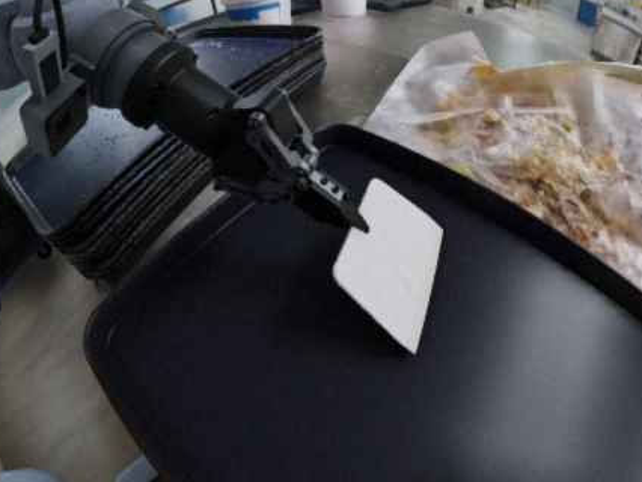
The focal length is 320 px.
Prompt: i need the depth for the white plastic scraper seen at [400, 267]
In millimetres, please.
Response: The camera is 253 mm from the white plastic scraper seen at [400, 267].

Prompt: Is it the case that the plain white bucket seen at [350, 0] is closer to the camera than the black baking tray seen at [143, 164]? True or false?
Response: false

Prompt: Can you tell how far the dark tray seen at [110, 262] is from the camera, in millimetres?
Response: It's about 329 mm away.

